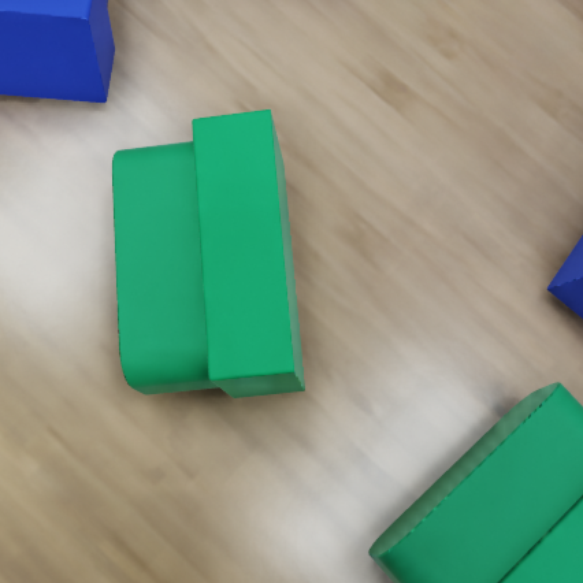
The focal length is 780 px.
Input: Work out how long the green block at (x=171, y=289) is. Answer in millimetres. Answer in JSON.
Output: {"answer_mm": 60}
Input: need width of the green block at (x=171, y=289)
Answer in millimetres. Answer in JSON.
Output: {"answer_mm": 41}
